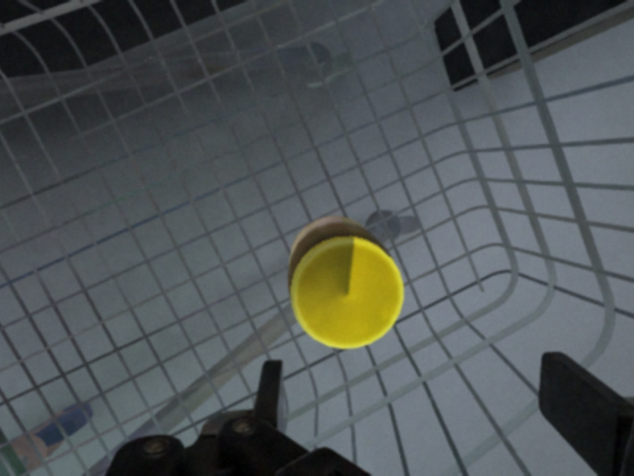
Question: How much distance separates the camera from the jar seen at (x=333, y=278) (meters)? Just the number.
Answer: 0.256

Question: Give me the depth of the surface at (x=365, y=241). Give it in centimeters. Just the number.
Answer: 25.5

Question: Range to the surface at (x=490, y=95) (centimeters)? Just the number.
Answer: 28.4

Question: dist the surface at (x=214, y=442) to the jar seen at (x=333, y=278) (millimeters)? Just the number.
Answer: 153

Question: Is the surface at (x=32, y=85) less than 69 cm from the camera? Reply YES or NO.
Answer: YES.

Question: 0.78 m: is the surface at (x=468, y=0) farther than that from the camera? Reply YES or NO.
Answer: NO.

